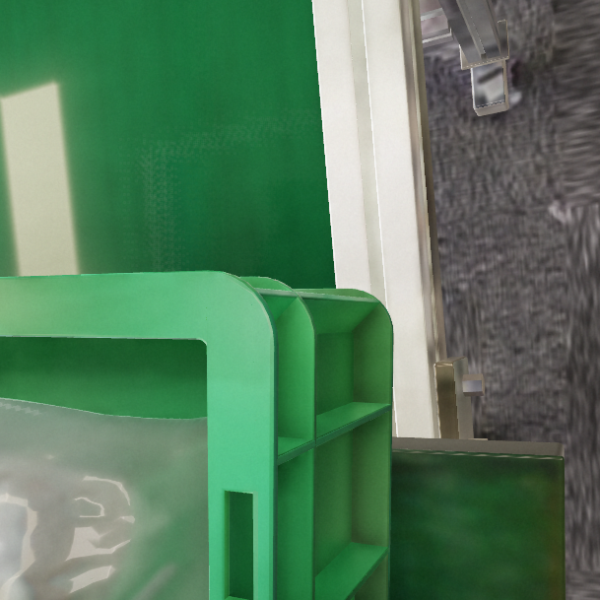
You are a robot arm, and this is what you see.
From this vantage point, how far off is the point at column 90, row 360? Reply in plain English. It's roughly 295mm from the lens.
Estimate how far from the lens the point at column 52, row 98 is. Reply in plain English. Roughly 460mm.
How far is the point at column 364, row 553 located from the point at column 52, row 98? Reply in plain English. That's roughly 357mm.
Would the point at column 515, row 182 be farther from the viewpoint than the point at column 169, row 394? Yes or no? Yes
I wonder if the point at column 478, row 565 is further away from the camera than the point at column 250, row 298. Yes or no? Yes
